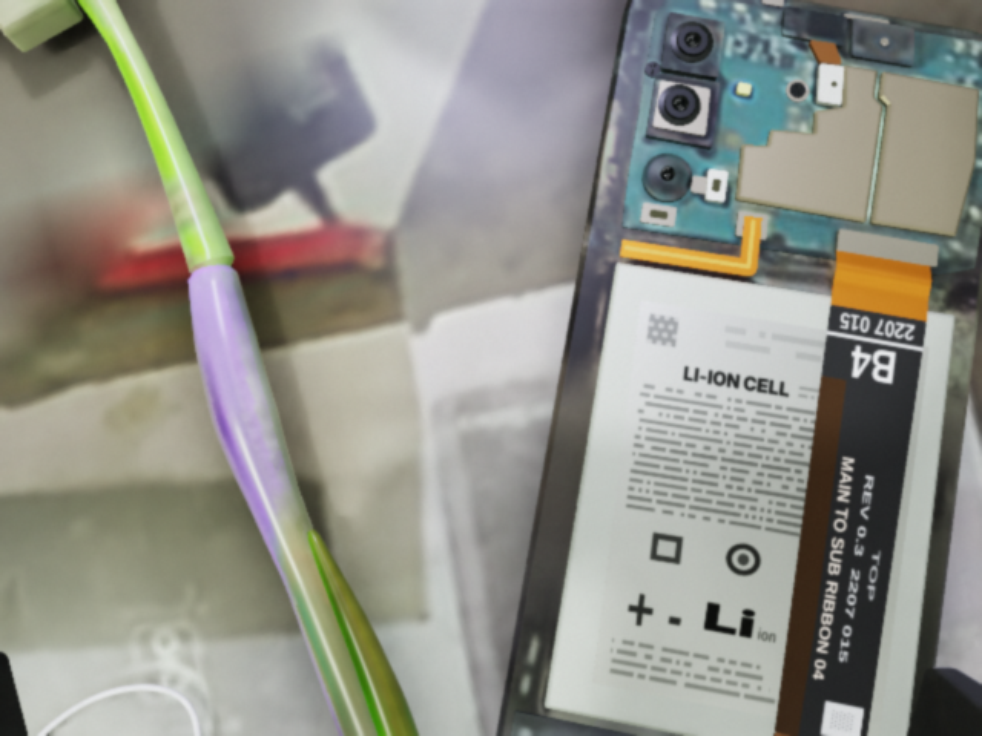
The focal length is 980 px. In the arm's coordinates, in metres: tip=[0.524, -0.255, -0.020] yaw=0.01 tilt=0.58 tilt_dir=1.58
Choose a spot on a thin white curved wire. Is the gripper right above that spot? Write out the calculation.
Thin white curved wire: at (92, 698)
Where the gripper would land: (472, 620)
Gap right in the picture ≈ -0.067 m
Gap up in the picture ≈ -0.014 m
Picture right, in the arm's axes = (cos(yaw), sin(yaw)) = (cos(0.01), sin(0.01)) = (1.000, 0.010)
Picture up, in the arm's axes = (-sin(yaw), cos(yaw)) = (-0.010, 1.000)
Move = gap right × picture right + gap up × picture up = -0.067 × (1.000, 0.010) + (-0.014) × (-0.010, 1.000) = (-0.067, -0.015) m
Goal = tip + move = (0.524, -0.255) + (-0.067, -0.015) = (0.457, -0.270) m
Distance to move = √((-0.067)² + (-0.015)²) = 0.069 m
Lined up (within 0.02 m)? 0.069 ≥ 0.02, so no
